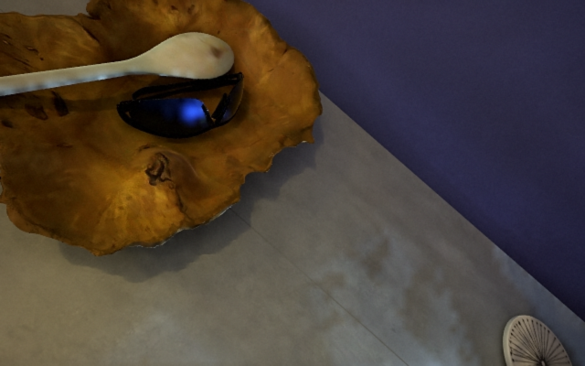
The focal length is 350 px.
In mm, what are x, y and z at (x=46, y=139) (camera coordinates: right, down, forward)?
(-175, -31, 249)

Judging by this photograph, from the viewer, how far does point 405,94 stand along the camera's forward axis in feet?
1.40

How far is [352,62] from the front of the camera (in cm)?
43.5

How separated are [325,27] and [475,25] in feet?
0.54

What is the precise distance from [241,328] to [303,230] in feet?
0.36

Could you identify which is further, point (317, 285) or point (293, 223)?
point (293, 223)

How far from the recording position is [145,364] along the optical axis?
0.789 ft

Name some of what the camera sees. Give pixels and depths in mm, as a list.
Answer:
- wooden spoon [198,62]: 346 mm

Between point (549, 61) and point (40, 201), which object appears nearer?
point (40, 201)

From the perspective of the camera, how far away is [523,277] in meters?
0.46

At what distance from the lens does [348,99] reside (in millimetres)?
470

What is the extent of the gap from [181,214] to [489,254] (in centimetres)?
39.4

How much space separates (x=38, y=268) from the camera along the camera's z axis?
24.1 centimetres

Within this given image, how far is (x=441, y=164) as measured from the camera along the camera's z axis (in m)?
0.46

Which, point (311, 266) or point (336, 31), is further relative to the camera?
point (336, 31)

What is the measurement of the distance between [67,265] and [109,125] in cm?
11.7

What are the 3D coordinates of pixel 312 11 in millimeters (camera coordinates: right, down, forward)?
(24, -206, 420)

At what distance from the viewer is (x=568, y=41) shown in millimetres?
319
